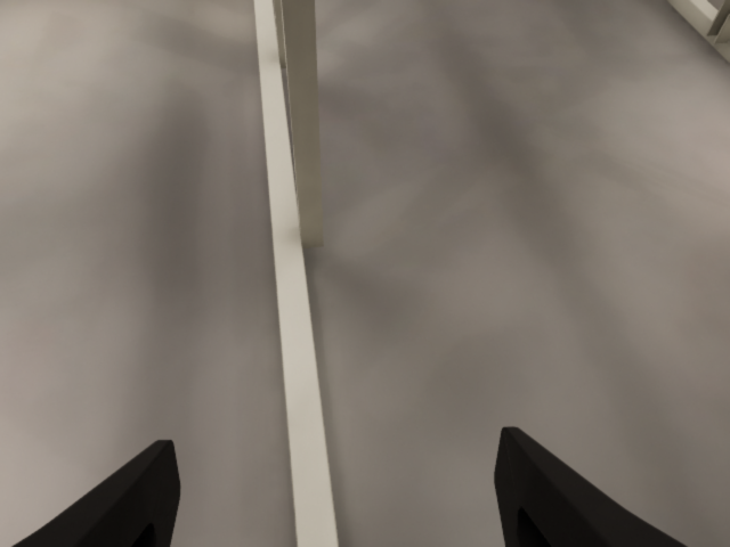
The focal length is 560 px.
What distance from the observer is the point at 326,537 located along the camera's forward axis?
0.514 ft

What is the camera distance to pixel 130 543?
0.087 metres

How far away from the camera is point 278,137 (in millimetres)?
264

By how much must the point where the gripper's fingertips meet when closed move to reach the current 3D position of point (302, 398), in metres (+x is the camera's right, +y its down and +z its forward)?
(-0.015, 0.004, 0.071)

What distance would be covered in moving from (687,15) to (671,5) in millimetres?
20

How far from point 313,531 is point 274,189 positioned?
0.458 feet

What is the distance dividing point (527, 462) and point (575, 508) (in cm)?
1.7

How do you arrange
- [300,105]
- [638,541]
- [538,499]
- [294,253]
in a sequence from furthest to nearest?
[294,253]
[300,105]
[538,499]
[638,541]

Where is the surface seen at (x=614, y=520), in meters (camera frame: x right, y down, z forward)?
(0.032, 0.032, 0.073)

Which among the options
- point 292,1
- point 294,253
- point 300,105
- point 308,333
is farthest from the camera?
point 294,253

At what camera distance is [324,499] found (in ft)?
0.535

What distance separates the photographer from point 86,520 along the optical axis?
0.252 ft

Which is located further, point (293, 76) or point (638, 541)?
point (293, 76)

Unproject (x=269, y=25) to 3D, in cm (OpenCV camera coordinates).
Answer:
(-5.5, -14.4, 32.6)

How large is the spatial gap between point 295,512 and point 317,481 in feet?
0.034

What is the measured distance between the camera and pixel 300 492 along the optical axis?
0.164m

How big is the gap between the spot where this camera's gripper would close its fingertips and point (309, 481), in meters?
0.062

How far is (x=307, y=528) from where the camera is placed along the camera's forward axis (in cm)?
15.8

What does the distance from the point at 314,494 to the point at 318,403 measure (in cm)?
2.8

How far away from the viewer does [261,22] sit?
1.077 feet

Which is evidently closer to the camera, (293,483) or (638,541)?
(638,541)

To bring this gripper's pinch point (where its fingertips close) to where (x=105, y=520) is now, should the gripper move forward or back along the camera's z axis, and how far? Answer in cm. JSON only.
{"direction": "back", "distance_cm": 3.3}

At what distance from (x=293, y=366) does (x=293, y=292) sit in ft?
0.102

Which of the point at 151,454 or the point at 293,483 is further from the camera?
the point at 293,483

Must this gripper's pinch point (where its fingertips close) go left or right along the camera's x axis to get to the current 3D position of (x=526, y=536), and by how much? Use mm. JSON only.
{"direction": "right", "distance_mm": 33}

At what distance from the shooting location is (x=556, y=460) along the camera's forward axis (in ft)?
0.300

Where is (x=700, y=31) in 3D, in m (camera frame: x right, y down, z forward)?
(0.214, -0.154, 0.358)
